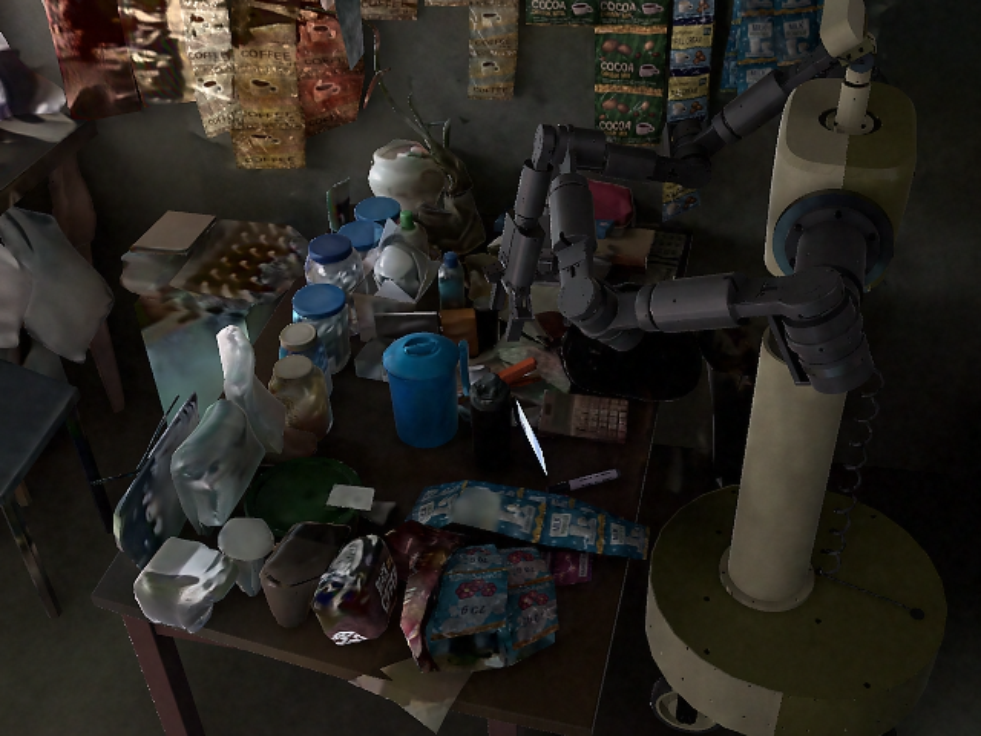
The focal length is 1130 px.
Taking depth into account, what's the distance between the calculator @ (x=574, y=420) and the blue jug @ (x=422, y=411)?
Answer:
Roughly 0.30 m.
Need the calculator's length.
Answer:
It measures roughly 0.16 m.
